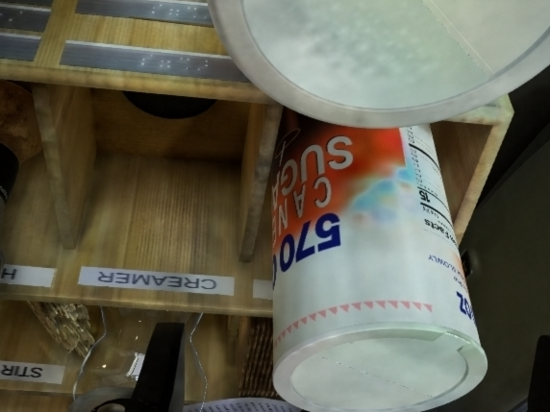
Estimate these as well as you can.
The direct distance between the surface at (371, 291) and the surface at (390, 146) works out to seven centimetres.
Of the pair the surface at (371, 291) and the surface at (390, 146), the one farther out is the surface at (390, 146).
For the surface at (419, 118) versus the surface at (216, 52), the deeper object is the surface at (216, 52).
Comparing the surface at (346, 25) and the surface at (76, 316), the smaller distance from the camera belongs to the surface at (346, 25).
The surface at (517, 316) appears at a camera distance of thirty-five centimetres.
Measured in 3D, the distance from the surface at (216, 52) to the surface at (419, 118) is fourteen centimetres.
